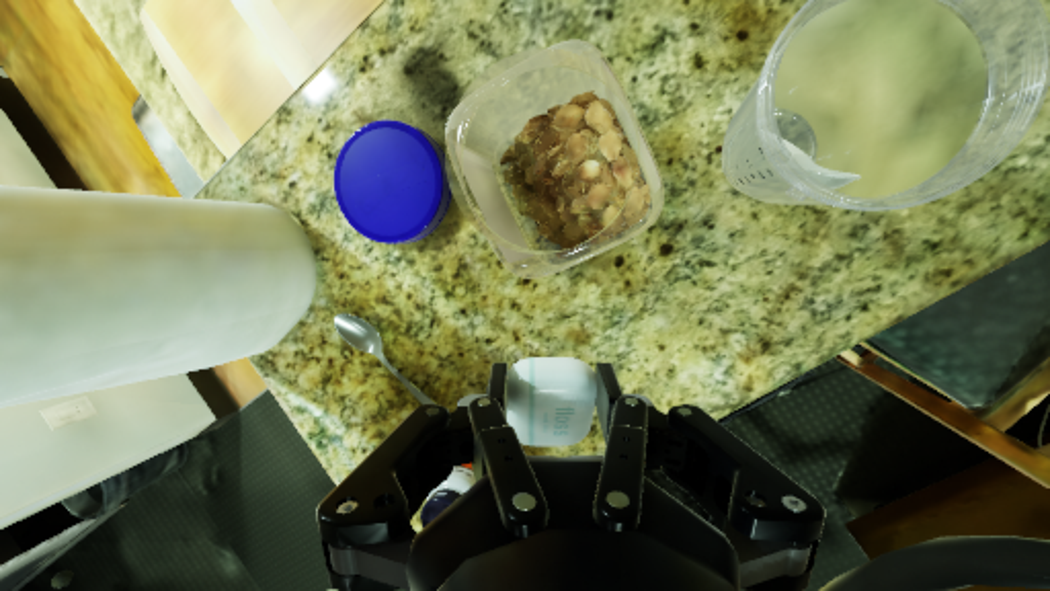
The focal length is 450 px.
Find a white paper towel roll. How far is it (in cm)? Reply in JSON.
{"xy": [66, 278], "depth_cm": 26.2}
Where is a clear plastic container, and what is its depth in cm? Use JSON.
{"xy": [505, 144], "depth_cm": 40.6}
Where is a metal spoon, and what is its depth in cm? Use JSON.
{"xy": [347, 327], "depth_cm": 46.5}
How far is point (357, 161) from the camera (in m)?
0.423
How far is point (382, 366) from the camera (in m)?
0.475
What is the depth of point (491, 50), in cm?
40.3
